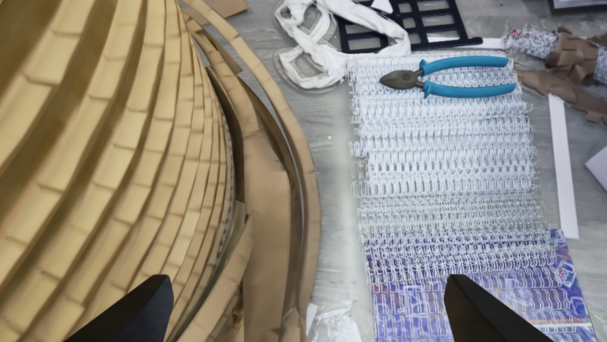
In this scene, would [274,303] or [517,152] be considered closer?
[274,303]

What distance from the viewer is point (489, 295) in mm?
88

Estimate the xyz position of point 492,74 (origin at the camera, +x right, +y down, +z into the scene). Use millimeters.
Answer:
(221, -113, 420)

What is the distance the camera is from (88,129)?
12.1cm

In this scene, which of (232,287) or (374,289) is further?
(374,289)

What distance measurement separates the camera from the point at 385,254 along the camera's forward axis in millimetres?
374

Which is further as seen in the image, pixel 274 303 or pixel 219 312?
pixel 274 303

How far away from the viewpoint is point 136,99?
15.2 centimetres

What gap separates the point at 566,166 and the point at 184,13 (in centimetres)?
44.2

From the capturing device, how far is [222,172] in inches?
11.16

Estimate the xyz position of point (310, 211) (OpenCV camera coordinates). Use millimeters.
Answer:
(7, 41, 360)

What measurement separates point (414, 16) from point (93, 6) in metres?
0.481

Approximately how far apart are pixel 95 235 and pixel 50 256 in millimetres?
20

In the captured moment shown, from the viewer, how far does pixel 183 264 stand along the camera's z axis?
23.2 centimetres

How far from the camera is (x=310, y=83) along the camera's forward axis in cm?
45.9

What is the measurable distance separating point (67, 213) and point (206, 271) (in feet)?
0.526

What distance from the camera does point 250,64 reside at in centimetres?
35.2

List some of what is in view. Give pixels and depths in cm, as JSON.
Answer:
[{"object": "blue handled pliers", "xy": [390, 78], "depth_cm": 41.3}, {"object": "black plastic grid", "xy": [458, 25], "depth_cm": 49.6}, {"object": "crumpled brown strip", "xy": [592, 101], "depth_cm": 43.8}, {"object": "white cloth rag", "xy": [319, 52], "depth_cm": 47.5}]
